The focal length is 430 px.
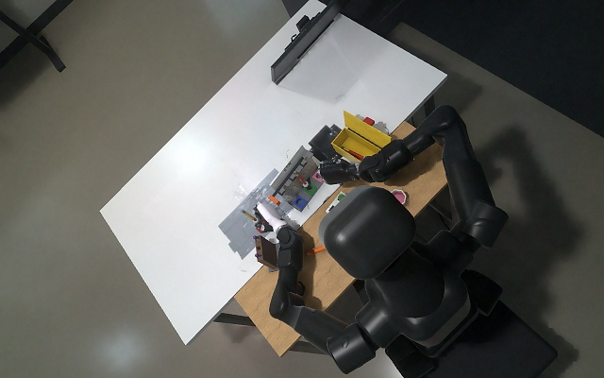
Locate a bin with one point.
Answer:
(357, 138)

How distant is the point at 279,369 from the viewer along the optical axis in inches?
84.45

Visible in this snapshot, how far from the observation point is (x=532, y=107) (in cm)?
220.7

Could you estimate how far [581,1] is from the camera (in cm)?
232.8

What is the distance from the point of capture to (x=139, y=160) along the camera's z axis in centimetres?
302.2

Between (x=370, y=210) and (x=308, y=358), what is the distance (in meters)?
1.64

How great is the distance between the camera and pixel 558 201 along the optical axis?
199.8cm

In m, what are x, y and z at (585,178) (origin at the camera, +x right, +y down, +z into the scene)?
(1.331, -0.051, 1.997)

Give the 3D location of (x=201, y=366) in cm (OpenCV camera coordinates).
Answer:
(-54.1, 95.3, 229.1)

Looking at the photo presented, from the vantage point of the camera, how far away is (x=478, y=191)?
3.297 ft

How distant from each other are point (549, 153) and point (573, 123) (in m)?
0.20

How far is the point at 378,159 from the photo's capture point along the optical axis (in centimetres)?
126.9

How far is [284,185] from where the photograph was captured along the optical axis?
1.47 m

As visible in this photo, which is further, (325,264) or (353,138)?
(353,138)

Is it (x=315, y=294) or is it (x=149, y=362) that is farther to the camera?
(x=149, y=362)

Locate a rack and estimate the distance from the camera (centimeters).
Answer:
(302, 165), 147.0 centimeters

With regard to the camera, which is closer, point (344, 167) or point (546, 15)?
point (344, 167)

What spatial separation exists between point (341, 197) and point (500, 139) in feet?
3.90

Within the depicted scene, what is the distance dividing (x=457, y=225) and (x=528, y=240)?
47.32 inches
